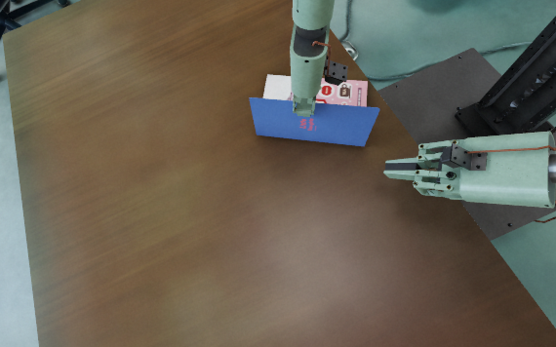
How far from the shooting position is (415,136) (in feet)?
3.911

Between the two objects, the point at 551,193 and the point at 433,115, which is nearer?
the point at 551,193

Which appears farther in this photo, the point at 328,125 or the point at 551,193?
the point at 328,125

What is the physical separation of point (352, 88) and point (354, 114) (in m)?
0.184

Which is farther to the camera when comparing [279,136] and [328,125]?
[279,136]

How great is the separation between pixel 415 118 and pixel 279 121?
2.207 ft

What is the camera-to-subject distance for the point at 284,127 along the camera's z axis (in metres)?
0.712

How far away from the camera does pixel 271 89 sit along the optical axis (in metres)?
0.800

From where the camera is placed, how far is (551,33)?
854 millimetres

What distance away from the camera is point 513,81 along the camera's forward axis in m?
1.044

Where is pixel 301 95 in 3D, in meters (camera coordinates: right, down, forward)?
(0.029, -0.114, 0.509)

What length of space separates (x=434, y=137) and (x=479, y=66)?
30.4cm

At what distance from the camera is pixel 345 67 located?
1.741ft

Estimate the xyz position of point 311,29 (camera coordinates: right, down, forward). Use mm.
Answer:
(36, -172, 419)

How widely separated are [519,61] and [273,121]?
65.5 centimetres

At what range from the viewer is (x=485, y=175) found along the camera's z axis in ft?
1.791

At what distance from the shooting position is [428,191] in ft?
2.031

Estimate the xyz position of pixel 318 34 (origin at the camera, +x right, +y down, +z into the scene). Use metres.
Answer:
(0.046, -0.172, 0.436)

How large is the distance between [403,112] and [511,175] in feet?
2.391

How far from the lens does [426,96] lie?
4.060ft

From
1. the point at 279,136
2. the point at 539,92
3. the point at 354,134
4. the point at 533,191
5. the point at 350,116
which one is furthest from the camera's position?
the point at 539,92

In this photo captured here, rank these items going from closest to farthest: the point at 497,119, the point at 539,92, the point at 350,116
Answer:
the point at 350,116, the point at 539,92, the point at 497,119

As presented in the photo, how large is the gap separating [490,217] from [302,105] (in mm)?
776
